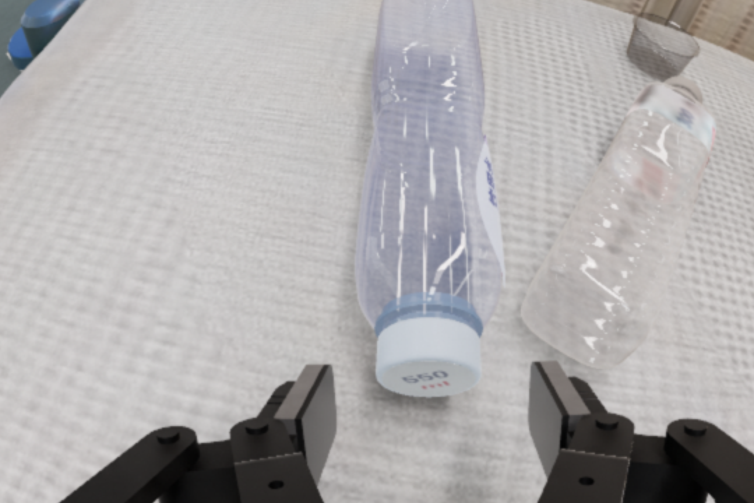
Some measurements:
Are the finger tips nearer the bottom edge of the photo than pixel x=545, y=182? yes
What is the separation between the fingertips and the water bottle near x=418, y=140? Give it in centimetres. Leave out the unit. 10.4
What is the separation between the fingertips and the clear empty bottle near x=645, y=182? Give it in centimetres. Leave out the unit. 14.2
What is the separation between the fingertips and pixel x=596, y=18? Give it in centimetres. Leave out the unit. 38.5
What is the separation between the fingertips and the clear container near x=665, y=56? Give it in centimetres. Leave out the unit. 32.8
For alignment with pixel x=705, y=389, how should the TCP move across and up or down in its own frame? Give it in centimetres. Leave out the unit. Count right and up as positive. [13.0, -3.5]
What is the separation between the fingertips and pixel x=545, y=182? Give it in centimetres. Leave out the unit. 17.2
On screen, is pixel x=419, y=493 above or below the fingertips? below
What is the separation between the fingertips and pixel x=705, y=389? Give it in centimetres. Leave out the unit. 15.6
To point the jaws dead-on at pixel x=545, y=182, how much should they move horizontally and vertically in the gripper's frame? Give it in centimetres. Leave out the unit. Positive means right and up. [6.1, 5.4]
